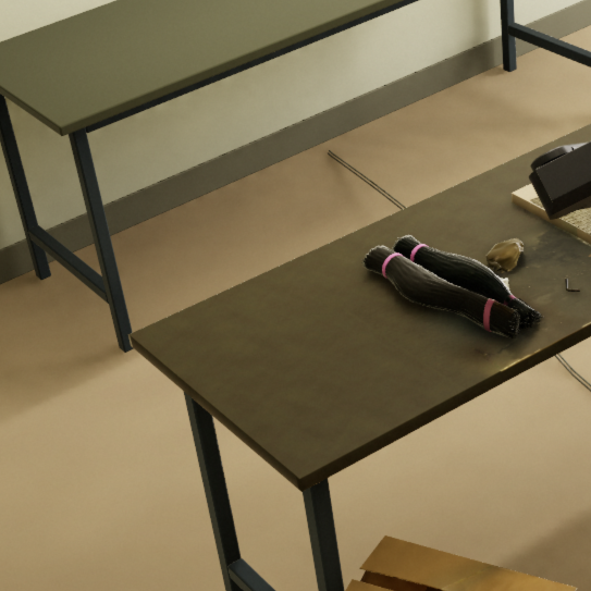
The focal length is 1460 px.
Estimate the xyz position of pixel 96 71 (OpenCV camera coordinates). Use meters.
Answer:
(-0.572, -0.644, 4.211)

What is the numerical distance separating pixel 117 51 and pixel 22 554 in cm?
150.6

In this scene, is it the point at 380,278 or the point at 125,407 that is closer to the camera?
the point at 380,278

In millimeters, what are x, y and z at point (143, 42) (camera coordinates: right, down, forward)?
(-451, -748, 4341)

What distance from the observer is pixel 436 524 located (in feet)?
11.887

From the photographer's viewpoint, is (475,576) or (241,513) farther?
(241,513)

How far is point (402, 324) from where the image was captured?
296.5 centimetres

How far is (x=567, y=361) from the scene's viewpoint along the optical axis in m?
4.108

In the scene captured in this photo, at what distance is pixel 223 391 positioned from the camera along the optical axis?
2.853m

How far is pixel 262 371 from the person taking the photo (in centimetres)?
289.1

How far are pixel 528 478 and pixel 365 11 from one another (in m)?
1.525

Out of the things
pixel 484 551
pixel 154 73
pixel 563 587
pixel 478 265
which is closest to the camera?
pixel 563 587

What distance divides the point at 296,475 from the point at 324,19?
2058 mm

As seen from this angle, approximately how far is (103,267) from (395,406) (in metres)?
1.711

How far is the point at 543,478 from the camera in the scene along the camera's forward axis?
12.183 feet

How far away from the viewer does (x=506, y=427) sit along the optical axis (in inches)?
153.63

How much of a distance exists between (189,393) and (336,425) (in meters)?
0.339

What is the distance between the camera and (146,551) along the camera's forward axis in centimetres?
367.7

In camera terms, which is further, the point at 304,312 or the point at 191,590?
the point at 191,590

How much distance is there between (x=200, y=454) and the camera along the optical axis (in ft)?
10.320

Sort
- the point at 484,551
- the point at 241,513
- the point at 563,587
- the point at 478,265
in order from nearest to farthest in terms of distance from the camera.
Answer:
the point at 563,587
the point at 478,265
the point at 484,551
the point at 241,513

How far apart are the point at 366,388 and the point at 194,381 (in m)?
0.348

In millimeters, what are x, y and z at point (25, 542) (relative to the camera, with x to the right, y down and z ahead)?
(-695, 636, 3763)
